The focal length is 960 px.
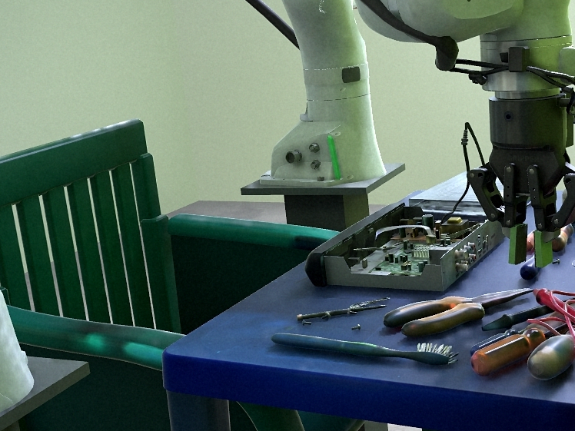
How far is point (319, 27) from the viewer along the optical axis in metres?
1.55

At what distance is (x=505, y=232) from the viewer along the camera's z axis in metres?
0.99

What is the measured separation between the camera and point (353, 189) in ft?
5.21

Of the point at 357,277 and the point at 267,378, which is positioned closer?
the point at 267,378

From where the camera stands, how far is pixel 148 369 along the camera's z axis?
1.21 m

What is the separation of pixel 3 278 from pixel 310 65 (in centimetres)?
61.4

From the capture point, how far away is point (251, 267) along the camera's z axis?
5.296 feet

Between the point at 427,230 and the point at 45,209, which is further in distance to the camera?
the point at 45,209

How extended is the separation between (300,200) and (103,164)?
0.35 metres

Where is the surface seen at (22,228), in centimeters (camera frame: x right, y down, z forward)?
(-38.1, 1.9, 138.6)

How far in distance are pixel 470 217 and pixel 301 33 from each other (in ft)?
1.46

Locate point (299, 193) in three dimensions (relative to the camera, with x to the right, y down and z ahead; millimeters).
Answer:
(20, -38, 1632)

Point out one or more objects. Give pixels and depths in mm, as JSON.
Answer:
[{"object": "large orange screwdriver", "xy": [487, 360], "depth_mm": 824}, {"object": "receiver box", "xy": [404, 235], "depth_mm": 1277}]

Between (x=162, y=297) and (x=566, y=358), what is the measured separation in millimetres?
977

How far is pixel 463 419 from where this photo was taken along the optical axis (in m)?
0.81

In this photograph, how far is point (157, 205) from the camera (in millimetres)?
1664

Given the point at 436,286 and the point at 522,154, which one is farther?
the point at 436,286

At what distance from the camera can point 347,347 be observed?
911 mm
